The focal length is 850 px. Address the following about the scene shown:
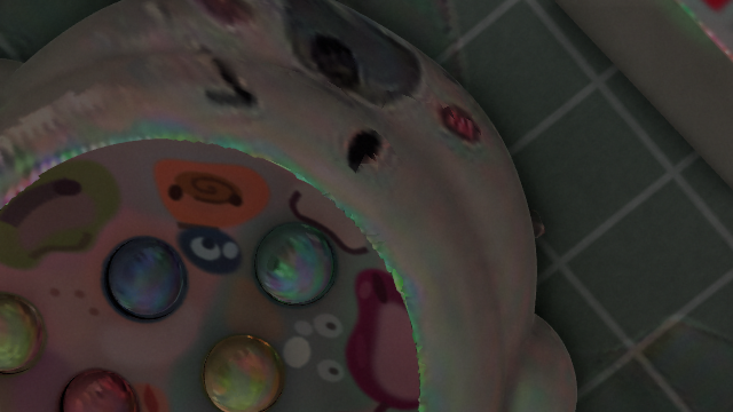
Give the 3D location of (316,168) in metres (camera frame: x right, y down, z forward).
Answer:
(-0.014, -0.010, 0.235)

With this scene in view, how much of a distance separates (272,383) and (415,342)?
0.041m

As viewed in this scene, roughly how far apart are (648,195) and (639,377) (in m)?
0.061

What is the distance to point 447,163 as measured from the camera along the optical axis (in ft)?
0.816

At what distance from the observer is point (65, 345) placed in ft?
0.790

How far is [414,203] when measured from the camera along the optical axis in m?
0.238

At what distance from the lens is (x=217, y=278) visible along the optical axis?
238 millimetres

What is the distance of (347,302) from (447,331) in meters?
0.029

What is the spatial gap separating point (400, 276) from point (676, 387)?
11.4cm

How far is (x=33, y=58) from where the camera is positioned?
26.2cm

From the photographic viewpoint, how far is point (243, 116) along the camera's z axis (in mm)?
235

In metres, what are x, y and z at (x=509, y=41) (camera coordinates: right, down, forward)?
(0.047, -0.054, 0.279)

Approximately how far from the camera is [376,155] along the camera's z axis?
23.8cm

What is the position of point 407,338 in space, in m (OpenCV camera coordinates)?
(0.011, 0.037, 0.237)

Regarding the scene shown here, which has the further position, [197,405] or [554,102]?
[554,102]

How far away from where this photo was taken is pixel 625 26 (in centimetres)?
23.9

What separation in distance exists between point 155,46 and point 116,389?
99 mm

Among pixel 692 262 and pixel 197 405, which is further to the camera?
pixel 692 262

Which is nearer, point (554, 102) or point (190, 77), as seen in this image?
point (190, 77)

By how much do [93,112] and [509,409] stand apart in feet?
0.489

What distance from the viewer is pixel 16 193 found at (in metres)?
0.238
